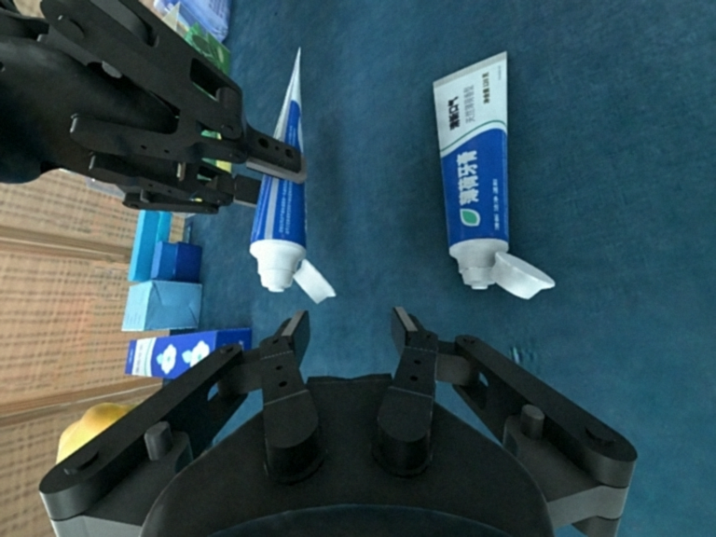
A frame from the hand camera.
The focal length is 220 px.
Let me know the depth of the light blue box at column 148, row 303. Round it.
about 31 cm
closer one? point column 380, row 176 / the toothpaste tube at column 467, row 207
the toothpaste tube at column 467, row 207
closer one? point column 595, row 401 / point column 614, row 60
point column 595, row 401
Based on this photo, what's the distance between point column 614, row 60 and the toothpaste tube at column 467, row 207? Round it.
about 14 cm
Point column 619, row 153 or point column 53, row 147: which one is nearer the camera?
point column 53, row 147
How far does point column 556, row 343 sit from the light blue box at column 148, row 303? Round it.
about 46 cm
